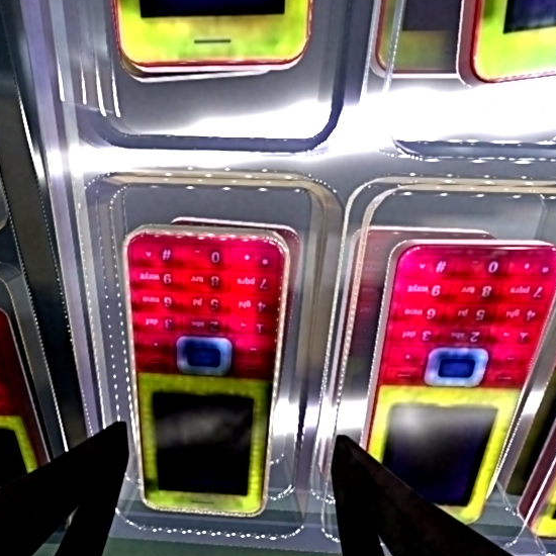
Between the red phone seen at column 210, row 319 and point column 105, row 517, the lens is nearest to point column 105, row 517.
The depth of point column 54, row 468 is 0.07 meters.
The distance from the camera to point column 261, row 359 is 0.13 meters.
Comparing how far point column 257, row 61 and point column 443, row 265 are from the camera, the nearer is point column 257, row 61.
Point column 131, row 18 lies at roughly 0.10 meters from the camera.
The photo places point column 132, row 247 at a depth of 0.12 meters.
